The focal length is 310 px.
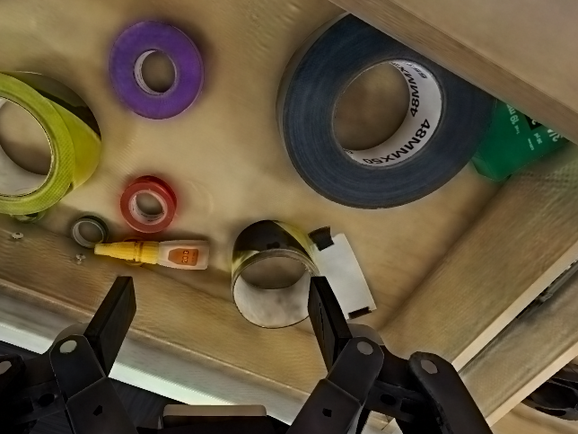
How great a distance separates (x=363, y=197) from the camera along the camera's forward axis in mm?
265

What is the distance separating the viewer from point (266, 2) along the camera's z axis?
0.23 metres

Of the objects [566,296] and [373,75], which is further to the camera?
[566,296]

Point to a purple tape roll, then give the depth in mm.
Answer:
(130, 90), 218 mm

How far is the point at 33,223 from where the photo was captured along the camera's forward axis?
273 mm

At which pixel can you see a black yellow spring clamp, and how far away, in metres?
(573, 392), 0.452 metres

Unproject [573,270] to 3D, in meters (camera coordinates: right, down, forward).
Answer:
(0.246, 0.041, 0.337)

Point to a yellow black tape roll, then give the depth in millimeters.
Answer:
(258, 243), 281 millimeters

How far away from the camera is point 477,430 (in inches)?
3.90

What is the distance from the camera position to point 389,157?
266 millimetres

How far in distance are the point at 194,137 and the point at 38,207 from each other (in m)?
0.14

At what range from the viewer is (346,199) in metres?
0.26

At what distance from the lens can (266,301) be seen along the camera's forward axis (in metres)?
0.33

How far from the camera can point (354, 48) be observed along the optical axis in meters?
0.21

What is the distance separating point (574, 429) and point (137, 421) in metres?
1.68

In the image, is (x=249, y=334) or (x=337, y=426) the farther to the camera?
(x=249, y=334)

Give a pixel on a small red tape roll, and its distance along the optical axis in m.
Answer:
(161, 194), 0.263 m

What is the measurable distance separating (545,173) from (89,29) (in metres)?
0.40

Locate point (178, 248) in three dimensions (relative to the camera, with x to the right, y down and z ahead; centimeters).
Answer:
(-11.1, 2.8, 29.1)

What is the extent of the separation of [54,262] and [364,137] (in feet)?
1.00

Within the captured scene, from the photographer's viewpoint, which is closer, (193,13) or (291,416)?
(193,13)
